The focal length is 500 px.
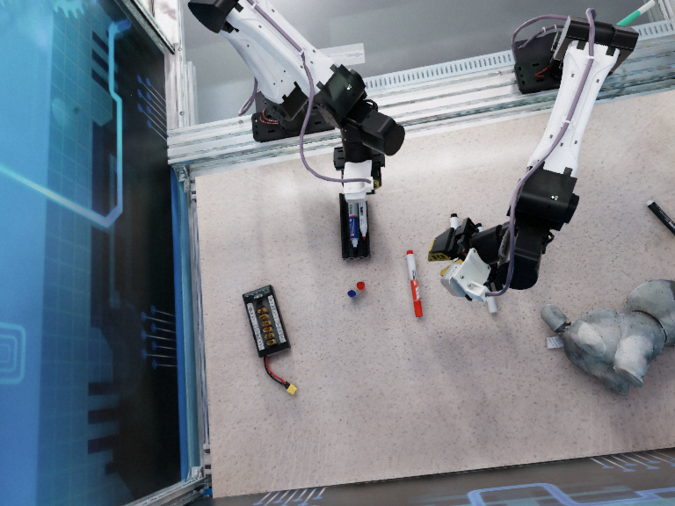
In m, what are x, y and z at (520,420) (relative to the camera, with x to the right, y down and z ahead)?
(0.350, 0.319, 0.954)

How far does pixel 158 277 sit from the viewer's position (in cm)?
106.9

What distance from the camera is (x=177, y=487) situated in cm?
96.7

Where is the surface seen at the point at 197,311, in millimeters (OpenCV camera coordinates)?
(-324, 135, 1155)

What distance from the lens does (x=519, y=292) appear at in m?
1.011

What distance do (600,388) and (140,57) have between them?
119.9 cm

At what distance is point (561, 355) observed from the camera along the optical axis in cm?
97.1

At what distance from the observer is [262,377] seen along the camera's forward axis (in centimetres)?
104.5

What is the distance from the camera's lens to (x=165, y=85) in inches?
49.62

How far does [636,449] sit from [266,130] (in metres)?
0.992

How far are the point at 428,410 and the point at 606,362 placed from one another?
0.333 m

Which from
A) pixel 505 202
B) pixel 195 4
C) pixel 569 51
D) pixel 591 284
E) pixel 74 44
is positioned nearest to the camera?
pixel 569 51

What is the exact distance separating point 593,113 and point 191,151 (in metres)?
0.915

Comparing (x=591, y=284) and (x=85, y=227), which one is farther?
(x=591, y=284)

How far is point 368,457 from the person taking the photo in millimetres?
977

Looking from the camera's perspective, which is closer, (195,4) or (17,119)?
(17,119)

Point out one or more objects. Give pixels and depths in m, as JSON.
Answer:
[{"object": "black aluminium profile bar", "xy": [345, 242], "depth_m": 1.075}, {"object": "black charging board", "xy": [266, 303], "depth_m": 1.073}, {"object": "grey plush toy", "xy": [599, 345], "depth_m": 0.848}]

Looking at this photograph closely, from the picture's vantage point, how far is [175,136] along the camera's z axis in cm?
121.9
